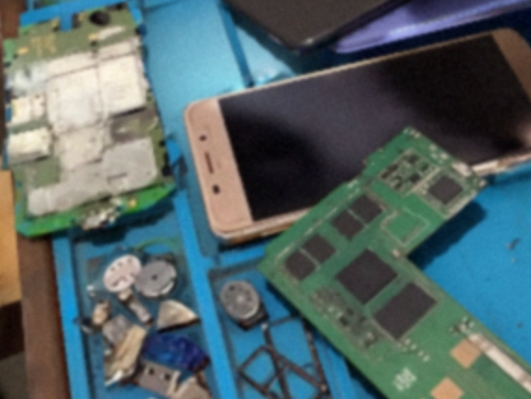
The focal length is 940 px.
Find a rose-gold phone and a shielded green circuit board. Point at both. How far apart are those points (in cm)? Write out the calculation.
Rose-gold phone: pixel (290, 126), depth ≈ 38.8 cm
Shielded green circuit board: pixel (60, 162), depth ≈ 38.0 cm
Gap in the image plane ≈ 9.3 cm
Depth gap = 38.8 - 38.0 = 0.8 cm
Distance = sqrt(gap in the image plane^2 + depth gap^2) = sqrt(9.3^2 + 0.8^2) = 9.3 cm
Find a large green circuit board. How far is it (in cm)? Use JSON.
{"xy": [419, 325], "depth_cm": 31.7}
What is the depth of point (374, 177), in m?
0.360
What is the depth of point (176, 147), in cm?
38.8
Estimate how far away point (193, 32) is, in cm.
44.9
